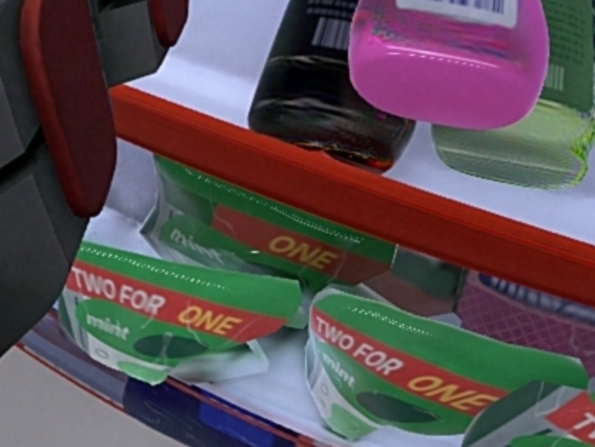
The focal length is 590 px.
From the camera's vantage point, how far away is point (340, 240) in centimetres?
41.2

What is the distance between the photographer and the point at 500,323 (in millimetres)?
382

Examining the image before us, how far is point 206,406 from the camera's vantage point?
0.647 m

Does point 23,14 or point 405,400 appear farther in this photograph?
point 405,400

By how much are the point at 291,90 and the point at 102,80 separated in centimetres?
15.8

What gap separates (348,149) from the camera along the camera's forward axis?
240 millimetres

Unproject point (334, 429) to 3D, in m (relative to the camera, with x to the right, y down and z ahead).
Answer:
(0.028, 0.189, 0.519)

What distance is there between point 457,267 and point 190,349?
22.8 cm

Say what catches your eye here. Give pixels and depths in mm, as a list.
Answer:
- pink bottle (463, 53): 190 mm

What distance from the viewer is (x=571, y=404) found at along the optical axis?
311 mm

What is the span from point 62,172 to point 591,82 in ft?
0.768

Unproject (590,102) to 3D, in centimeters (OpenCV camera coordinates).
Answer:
(12.5, -5.0, 22.7)

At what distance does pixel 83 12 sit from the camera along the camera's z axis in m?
0.073

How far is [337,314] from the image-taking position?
356 mm

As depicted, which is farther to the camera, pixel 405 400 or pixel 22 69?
pixel 405 400

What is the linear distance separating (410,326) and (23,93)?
1.011 feet

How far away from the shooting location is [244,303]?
39.9 centimetres
